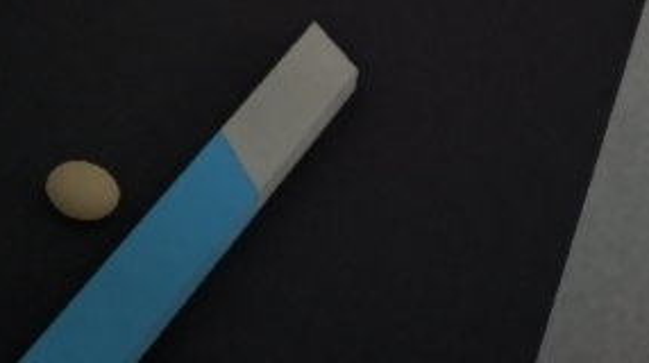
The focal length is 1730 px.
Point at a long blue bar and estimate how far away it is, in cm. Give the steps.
Location: (184, 214)
Opposite edges: (165, 190), (228, 245)
Apparent span = sqrt((228 - 165)^2 + (245 - 190)^2) = 84 px
Real span ≈ 2.9 cm
Distance from the camera = focal length * real span / apparent span = 1730 * 2.9 / 84 = 59.7 cm
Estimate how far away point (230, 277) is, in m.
0.601
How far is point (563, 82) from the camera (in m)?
0.654
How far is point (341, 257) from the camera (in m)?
0.609
